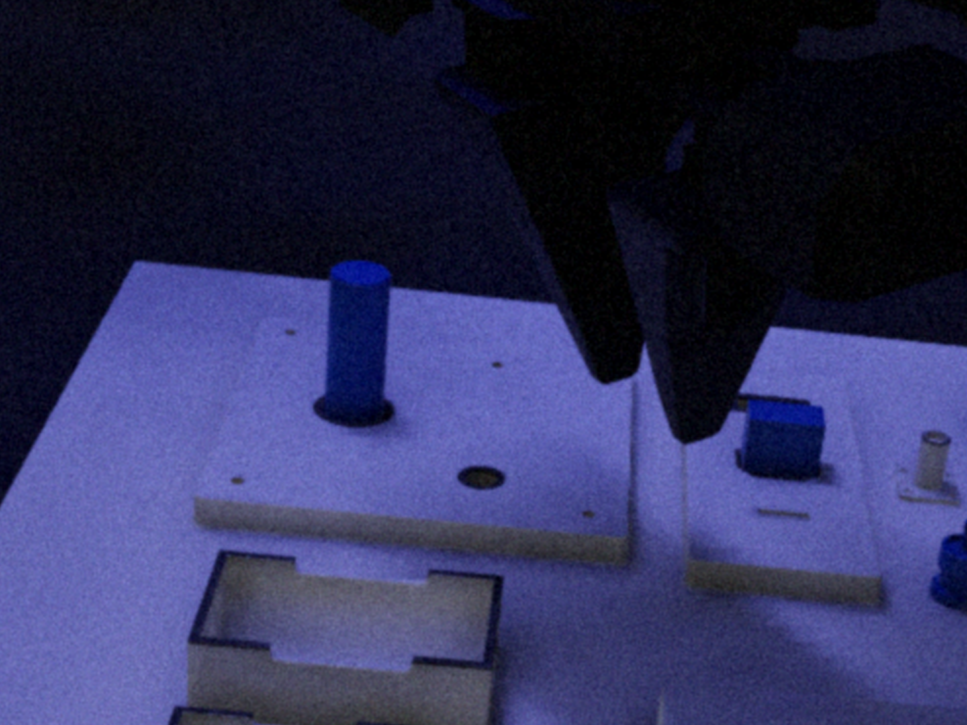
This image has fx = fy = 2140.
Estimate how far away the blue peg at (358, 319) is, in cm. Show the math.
Physical span ≈ 4.4 cm
Edge pixels: (354, 423), (361, 260)
Span in the image = √((361 − 354)² + (423 − 260)²) = 163 px
Depth = focal length × physical span ÷ span in the image = 2140 × 4.4 ÷ 163 = 57.8 cm
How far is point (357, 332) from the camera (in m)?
0.571
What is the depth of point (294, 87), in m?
0.855
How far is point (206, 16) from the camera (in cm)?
91.9
